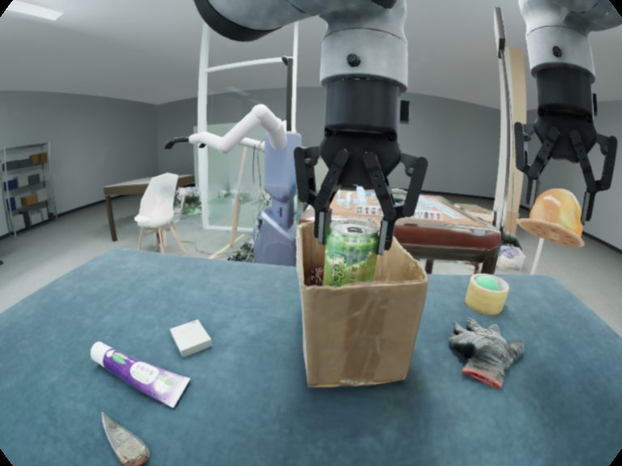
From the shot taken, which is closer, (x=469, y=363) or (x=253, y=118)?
(x=469, y=363)

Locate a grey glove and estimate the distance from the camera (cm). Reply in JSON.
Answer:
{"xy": [489, 347], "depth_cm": 29.1}

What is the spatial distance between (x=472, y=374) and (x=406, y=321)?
0.16m

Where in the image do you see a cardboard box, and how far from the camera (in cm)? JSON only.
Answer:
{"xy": [389, 307], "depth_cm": 25.1}

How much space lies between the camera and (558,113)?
0.17m

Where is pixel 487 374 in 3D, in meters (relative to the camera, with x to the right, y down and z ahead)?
(0.248, 0.198, 0.269)

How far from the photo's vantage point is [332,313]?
25.0cm

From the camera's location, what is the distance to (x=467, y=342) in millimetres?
306

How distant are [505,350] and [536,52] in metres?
0.41

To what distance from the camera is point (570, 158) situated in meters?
0.18

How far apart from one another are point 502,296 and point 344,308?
0.38 meters

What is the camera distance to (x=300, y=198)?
10.86 inches

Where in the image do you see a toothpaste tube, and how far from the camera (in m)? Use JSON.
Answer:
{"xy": [151, 377], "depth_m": 0.255}

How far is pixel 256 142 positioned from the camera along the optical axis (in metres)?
1.85

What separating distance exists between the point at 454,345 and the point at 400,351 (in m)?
0.13

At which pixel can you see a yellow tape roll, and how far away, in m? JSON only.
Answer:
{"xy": [478, 298], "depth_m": 0.434}

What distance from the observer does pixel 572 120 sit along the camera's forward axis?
0.533 ft

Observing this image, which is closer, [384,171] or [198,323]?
[384,171]

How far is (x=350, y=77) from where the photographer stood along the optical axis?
7.93 inches

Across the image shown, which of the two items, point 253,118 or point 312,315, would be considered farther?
point 253,118

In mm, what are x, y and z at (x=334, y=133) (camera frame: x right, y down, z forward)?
(23, -98, 243)
